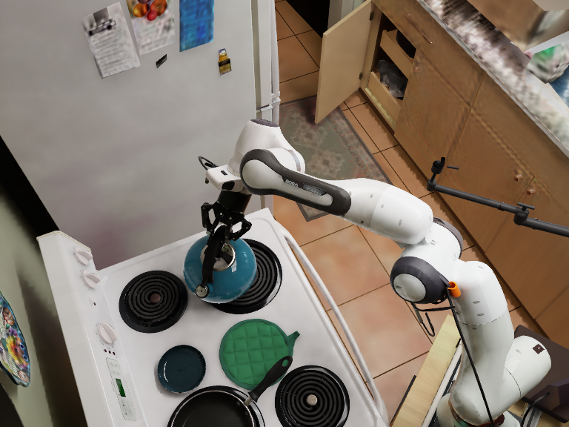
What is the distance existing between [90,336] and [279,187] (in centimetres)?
55.1

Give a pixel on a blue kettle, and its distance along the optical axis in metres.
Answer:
(245,270), 1.496 metres

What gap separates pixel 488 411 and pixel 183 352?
0.778m

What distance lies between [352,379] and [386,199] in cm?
56.4

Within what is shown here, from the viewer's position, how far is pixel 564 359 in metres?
1.601

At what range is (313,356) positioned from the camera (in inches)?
59.16

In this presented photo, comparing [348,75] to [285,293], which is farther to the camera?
[348,75]

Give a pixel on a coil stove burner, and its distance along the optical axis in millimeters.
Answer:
[154, 297], 1577 millimeters

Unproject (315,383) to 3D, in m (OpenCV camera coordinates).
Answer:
(0.080, 0.441, 1.452)

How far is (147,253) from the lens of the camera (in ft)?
5.442

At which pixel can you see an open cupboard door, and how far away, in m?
(347, 56), 2.865 m

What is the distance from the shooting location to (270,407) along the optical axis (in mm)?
1426

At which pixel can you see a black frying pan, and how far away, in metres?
(220, 406), 1.411 metres

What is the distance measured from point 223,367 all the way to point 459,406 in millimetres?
602

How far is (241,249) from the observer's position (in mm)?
1518

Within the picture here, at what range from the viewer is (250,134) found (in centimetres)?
129.0

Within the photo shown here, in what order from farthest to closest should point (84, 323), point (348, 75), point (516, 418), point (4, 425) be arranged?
point (348, 75) → point (516, 418) → point (84, 323) → point (4, 425)

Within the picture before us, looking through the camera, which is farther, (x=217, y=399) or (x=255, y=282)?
(x=255, y=282)

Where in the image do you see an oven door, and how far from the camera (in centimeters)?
(336, 311), 164.2 centimeters

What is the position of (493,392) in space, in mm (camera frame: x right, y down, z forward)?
(442, 378, 1182)

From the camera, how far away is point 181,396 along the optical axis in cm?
143.6

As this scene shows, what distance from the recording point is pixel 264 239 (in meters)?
1.700
